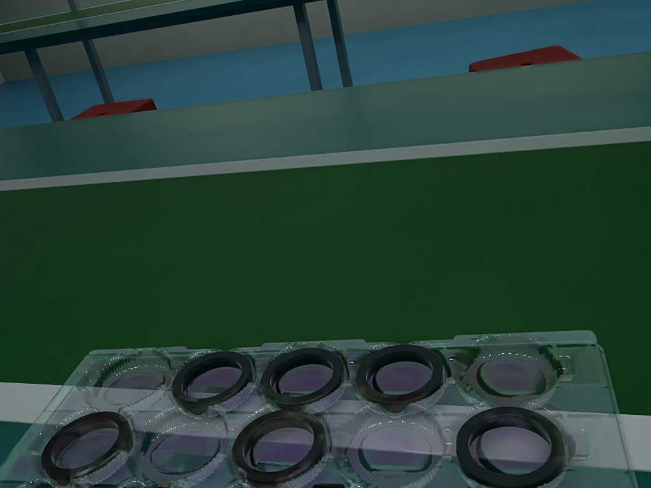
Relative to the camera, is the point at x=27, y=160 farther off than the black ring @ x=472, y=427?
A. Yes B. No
A

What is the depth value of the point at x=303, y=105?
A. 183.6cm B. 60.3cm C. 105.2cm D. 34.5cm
C

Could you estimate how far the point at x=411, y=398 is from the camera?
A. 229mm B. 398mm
B

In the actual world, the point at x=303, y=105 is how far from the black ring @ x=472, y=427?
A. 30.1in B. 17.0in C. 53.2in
A

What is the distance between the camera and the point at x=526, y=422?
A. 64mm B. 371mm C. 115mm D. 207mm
B

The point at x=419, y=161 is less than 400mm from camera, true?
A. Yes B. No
B

